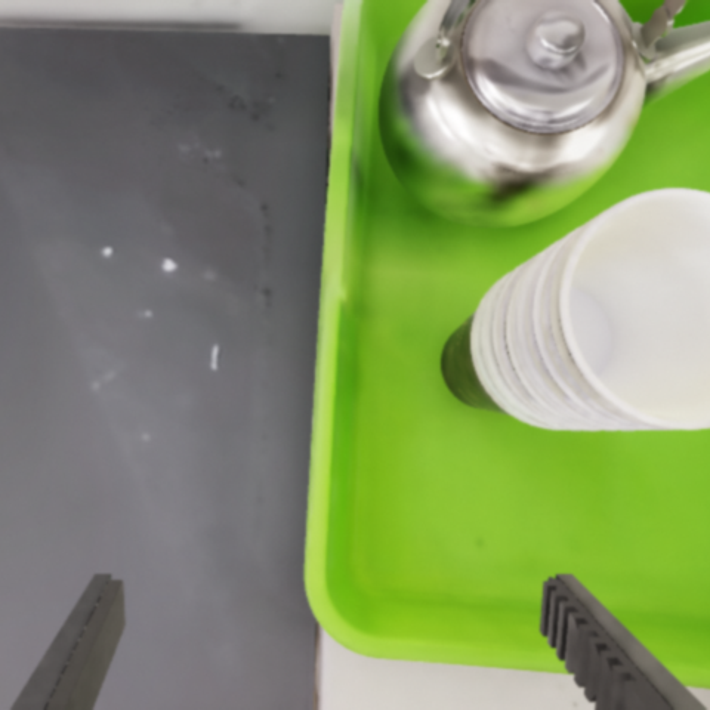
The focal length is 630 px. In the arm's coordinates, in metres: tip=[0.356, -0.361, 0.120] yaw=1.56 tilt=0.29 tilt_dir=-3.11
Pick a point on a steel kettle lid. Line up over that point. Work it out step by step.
Steel kettle lid: pixel (565, 62)
Where the gripper would land: (301, 500)
Offset right in the image ≈ 0.112 m
Offset up in the image ≈ 0.197 m
Image right, in the arm's axes = (cos(yaw), sin(yaw)) = (cos(1.56), sin(1.56)) = (0.011, 1.000)
Image up, in the arm's axes = (-sin(yaw), cos(yaw)) = (-1.000, 0.011)
Move = offset right × image right + offset up × image up = 0.112 × (0.011, 1.000) + 0.197 × (-1.000, 0.011) = (-0.196, 0.114) m
Goal = tip + move = (0.356, -0.361) + (-0.196, 0.114) = (0.160, -0.247) m
Length of the move = √((-0.196)² + 0.114²) = 0.227 m
Lined up before moving (within 0.02 m)? 0.227 ≥ 0.02, so no
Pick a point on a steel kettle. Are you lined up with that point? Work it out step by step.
Steel kettle: pixel (447, 145)
Where the gripper would land: (301, 500)
Offset right in the image ≈ 0.066 m
Offset up in the image ≈ 0.170 m
Image right, in the arm's axes = (cos(yaw), sin(yaw)) = (cos(1.56), sin(1.56)) = (0.011, 1.000)
Image up, in the arm's axes = (-sin(yaw), cos(yaw)) = (-1.000, 0.011)
Move = offset right × image right + offset up × image up = 0.066 × (0.011, 1.000) + 0.170 × (-1.000, 0.011) = (-0.169, 0.068) m
Goal = tip + move = (0.356, -0.361) + (-0.169, 0.068) = (0.187, -0.293) m
Length of the move = √((-0.169)² + 0.068²) = 0.182 m
Lined up (within 0.02 m)? 0.182 ≥ 0.02, so no
